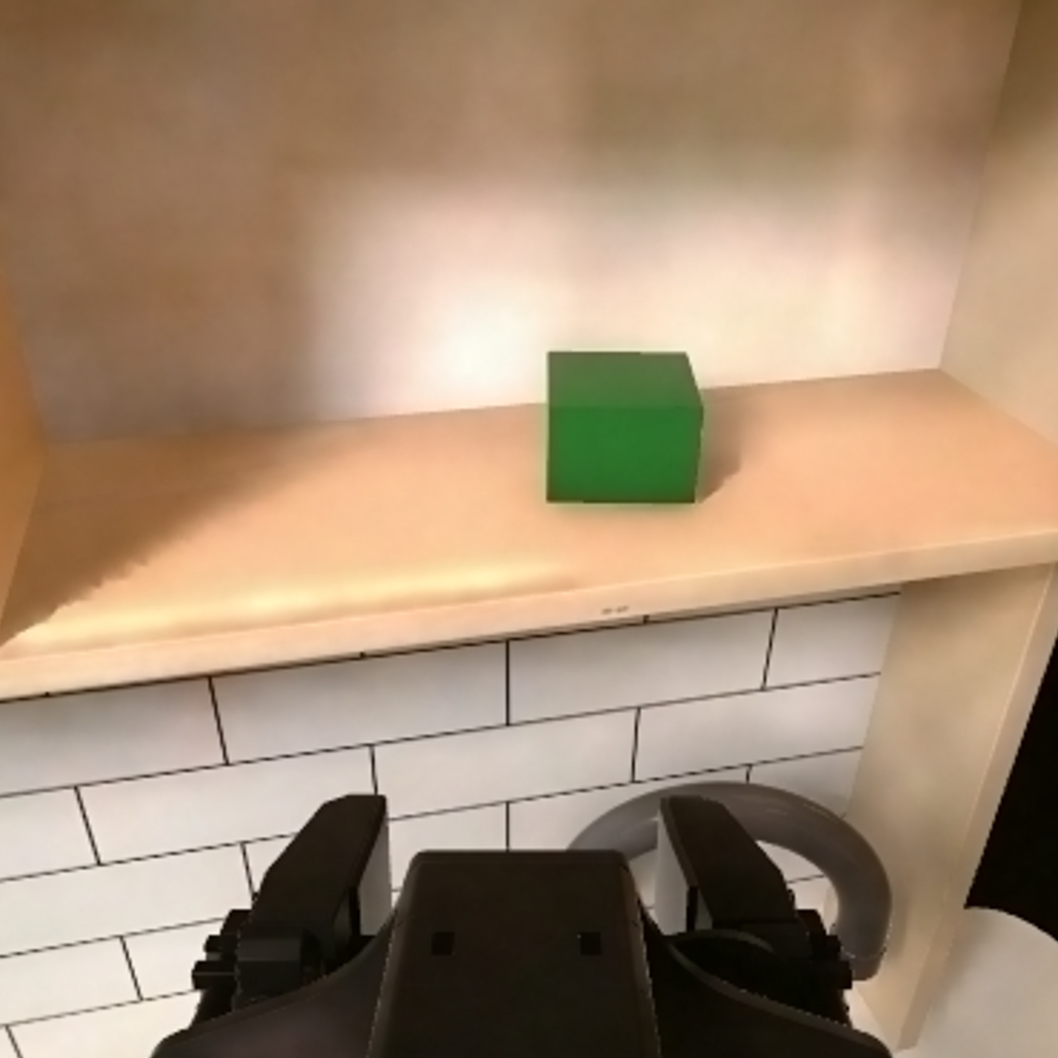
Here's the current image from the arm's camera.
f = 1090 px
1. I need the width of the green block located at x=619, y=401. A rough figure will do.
4 cm
